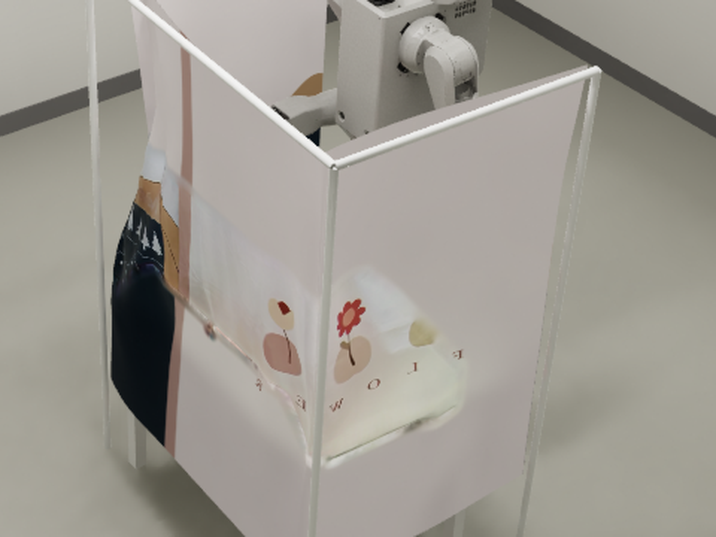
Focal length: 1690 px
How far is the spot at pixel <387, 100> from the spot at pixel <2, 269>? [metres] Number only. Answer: 2.06
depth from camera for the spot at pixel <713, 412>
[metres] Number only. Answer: 5.66
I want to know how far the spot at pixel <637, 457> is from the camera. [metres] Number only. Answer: 5.46
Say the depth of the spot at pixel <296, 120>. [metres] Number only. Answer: 4.82
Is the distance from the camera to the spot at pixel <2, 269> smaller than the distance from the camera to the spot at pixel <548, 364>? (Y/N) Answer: N.
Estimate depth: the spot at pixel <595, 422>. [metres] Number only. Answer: 5.58
